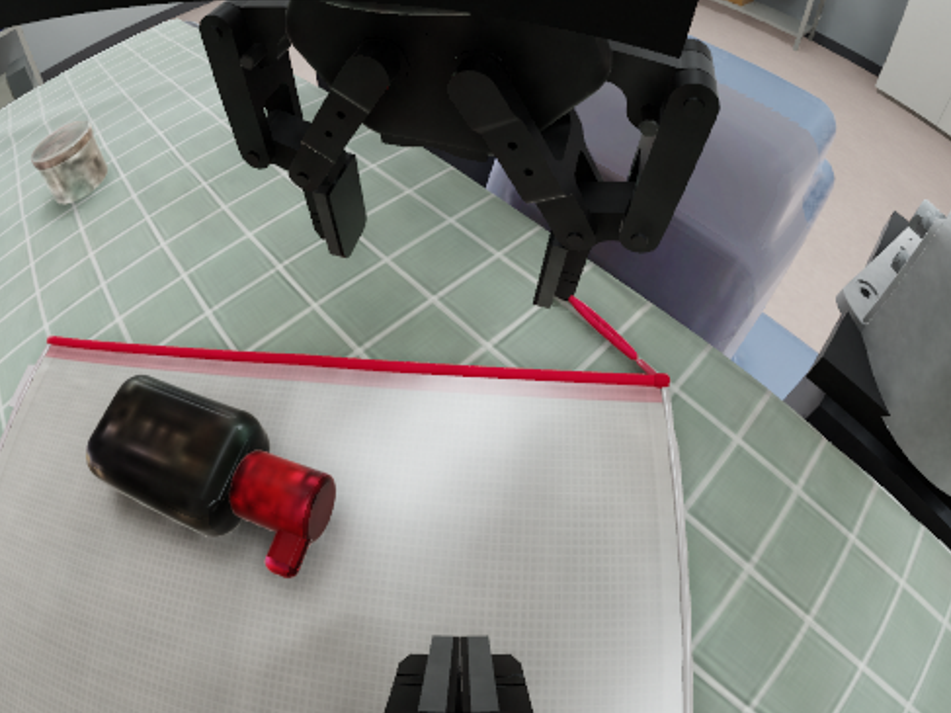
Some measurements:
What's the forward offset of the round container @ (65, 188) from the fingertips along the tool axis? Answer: About 18.7 centimetres, forward only.
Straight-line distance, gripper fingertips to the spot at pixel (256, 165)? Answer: Around 16.5 centimetres, I'd say.
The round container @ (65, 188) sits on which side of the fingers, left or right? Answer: Left, that's it.
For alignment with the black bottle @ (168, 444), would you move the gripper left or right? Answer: Left.
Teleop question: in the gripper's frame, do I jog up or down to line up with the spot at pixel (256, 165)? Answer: In gripper coordinates, pointing straight at the spot at pixel (256, 165) requires the gripper to move up.
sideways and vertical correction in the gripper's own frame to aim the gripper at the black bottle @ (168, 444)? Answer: The alignment correction needed for the black bottle @ (168, 444) in the gripper's own frame is 11.5 centimetres to the left and 4.7 centimetres up.
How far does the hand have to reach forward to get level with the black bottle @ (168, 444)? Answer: 7.0 centimetres from the fingertips.
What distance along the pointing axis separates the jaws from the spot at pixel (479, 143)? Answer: I'd say 1.2 centimetres.
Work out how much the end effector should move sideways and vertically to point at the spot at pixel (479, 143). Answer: 0.5 centimetres to the right and 13.4 centimetres up, roughly.
